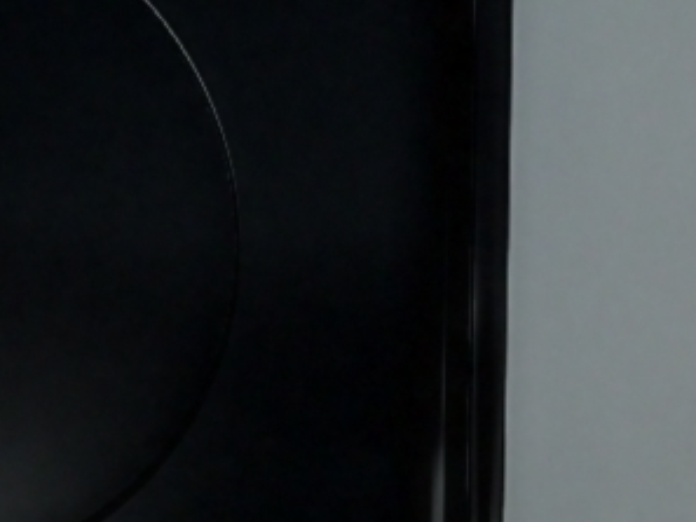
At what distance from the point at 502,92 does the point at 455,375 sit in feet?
0.114

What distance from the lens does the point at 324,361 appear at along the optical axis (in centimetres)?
15.5

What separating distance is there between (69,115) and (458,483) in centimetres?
6.1

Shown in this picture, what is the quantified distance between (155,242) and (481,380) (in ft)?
0.135

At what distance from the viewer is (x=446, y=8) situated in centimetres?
14.7

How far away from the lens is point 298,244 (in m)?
0.153

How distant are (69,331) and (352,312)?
0.107 feet

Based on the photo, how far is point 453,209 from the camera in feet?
0.493

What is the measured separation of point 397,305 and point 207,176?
0.026 metres

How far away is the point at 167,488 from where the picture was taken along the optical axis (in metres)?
0.159

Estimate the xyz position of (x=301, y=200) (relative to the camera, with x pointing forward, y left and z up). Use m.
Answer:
(0.152, 0.005, 0.007)

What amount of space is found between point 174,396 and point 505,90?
0.176 feet

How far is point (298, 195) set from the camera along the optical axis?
0.152 m

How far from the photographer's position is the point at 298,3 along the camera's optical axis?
0.148 meters

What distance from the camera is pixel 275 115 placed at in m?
0.151

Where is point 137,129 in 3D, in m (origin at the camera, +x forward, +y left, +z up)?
(0.154, 0.024, 0.015)

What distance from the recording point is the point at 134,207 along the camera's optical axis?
155 millimetres

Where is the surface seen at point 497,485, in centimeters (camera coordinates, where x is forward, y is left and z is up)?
(14.4, -1.6, -2.4)
